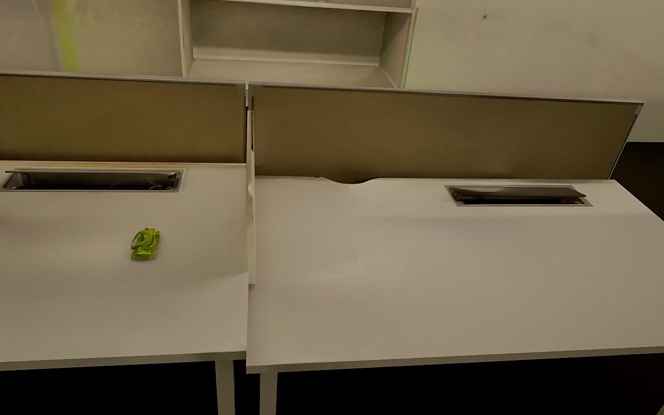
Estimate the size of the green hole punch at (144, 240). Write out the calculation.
True span ≈ 8.5 cm
Edge pixels: (139, 259), (149, 228)
Span in pixels = √((149 - 139)² + (259 - 228)²) = 33 px
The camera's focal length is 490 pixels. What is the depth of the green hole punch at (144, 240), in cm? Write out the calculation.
Distance from the camera = focal length × true span / span in pixels = 490 × 8.5 / 33 = 126.2 cm
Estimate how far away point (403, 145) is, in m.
1.725
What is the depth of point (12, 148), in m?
1.542
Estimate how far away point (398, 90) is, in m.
1.616
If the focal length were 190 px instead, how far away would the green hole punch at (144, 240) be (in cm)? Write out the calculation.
Distance from the camera = focal length × true span / span in pixels = 190 × 8.5 / 33 = 48.9 cm
